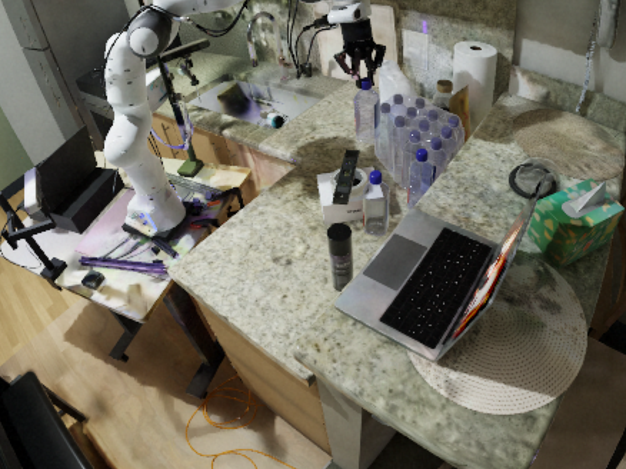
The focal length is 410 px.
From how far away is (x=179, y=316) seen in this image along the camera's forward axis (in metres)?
1.348

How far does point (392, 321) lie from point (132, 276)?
850 millimetres

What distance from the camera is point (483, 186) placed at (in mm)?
965

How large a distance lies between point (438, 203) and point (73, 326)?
200.0cm

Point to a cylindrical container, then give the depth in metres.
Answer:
(343, 270), 0.886 metres

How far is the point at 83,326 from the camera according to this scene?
1.962 m

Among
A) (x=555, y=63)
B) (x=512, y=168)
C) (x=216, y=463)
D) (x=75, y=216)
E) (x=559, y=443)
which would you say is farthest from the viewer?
(x=216, y=463)

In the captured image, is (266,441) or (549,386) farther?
(266,441)

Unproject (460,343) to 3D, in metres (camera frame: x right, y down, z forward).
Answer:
(0.266, 0.193, 0.684)

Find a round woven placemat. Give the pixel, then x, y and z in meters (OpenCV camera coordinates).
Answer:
[565, 137], at (0.776, -0.281, 1.069)

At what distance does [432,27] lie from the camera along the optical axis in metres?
1.314

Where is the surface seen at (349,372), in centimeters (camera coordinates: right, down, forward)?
(6.6, 23.6, 67.7)

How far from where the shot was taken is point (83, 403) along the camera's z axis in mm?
1635

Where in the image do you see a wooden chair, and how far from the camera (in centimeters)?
(596,413), 80.0 centimeters

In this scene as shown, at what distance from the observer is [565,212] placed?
735 millimetres

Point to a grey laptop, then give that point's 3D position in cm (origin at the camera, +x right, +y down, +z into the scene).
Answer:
(395, 288), at (15.8, 10.2, 77.2)

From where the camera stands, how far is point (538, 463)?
0.753 metres

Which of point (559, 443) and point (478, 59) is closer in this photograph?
point (559, 443)

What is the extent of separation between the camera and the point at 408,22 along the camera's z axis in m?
1.360

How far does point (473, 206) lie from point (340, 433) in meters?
0.678

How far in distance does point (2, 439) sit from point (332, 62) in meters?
1.895
